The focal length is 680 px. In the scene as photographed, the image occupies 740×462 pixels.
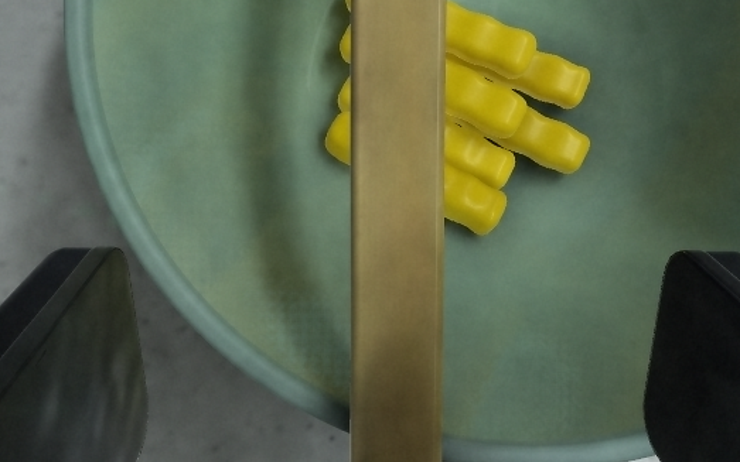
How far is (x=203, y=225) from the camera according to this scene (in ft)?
0.46

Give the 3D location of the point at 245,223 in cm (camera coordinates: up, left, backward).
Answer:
(0.2, 2.9, -15.8)

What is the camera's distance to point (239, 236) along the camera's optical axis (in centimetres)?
15.2

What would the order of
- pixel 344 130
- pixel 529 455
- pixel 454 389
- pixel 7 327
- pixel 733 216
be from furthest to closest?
pixel 344 130 → pixel 733 216 → pixel 454 389 → pixel 529 455 → pixel 7 327

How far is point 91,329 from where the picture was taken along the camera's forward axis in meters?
0.06

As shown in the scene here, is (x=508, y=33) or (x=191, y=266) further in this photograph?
(x=508, y=33)

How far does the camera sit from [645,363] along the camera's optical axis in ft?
0.46

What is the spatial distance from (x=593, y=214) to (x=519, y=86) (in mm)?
41

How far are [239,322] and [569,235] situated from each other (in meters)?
0.10

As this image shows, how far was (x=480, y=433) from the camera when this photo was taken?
0.12 m

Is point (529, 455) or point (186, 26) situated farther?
point (186, 26)

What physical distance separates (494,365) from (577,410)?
0.03 metres

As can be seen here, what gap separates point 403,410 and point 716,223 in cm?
9.8

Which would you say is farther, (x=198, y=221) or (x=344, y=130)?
(x=344, y=130)

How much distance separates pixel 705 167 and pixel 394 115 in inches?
4.01

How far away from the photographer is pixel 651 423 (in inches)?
2.77

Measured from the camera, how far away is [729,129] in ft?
0.56

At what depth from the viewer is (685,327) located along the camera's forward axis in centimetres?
6.2

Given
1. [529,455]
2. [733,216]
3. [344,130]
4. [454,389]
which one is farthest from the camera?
[344,130]

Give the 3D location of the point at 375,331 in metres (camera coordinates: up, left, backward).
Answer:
(-0.016, -0.001, -0.110)

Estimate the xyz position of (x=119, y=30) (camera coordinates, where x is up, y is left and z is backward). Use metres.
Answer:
(0.039, 0.049, -0.132)

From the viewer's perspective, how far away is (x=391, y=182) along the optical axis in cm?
11.1

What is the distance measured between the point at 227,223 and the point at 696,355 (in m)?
0.11
